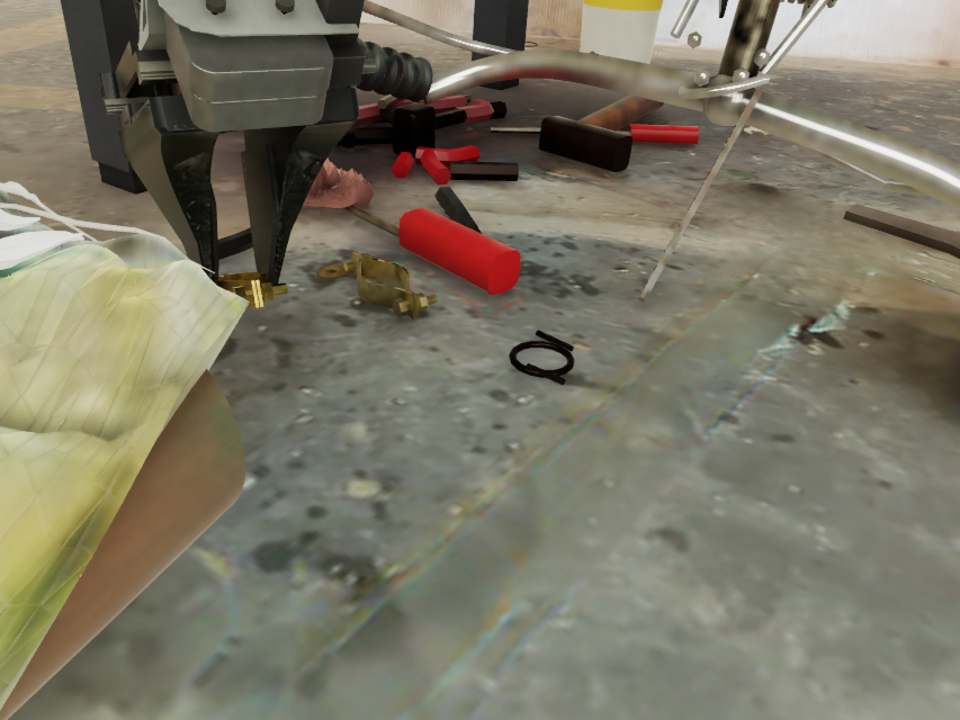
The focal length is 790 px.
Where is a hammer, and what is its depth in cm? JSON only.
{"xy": [602, 137], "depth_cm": 61.3}
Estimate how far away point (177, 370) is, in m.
0.19
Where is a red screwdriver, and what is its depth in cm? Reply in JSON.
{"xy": [638, 133], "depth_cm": 69.8}
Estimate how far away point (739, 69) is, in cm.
47.4
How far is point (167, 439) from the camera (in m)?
0.20
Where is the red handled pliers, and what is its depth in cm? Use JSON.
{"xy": [457, 164], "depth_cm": 58.6}
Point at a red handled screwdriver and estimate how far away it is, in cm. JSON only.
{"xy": [489, 253], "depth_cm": 41.4}
